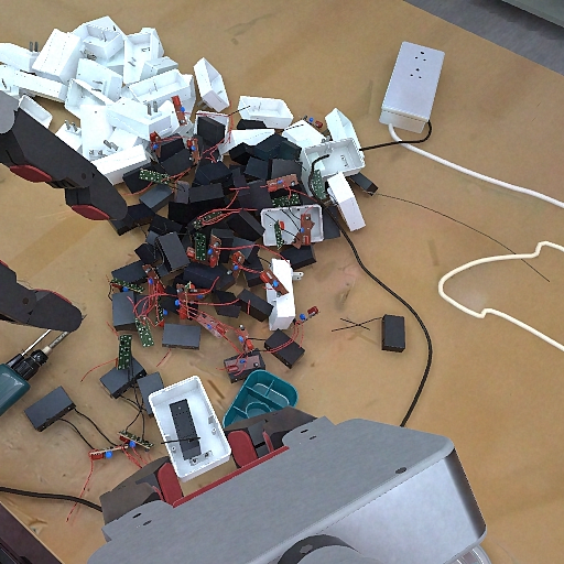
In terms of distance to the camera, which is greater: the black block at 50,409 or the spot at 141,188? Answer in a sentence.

Between the black block at 50,409 and the spot at 141,188, the one lying at greater depth is the spot at 141,188.

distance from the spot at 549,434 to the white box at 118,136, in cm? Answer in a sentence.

In the real scene, the spot at 549,434 and the white box at 118,136 are separated by 73.6 cm, point to point.

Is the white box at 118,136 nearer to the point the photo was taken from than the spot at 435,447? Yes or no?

No

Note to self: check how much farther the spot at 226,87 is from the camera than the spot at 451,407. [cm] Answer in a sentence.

Subtracting the depth of the spot at 451,407 from that of the spot at 226,87 gives 27.3 cm.

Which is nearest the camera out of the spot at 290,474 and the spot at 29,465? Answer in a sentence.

Between the spot at 29,465 and the spot at 290,474, the nearer to the camera turns out to be the spot at 290,474.

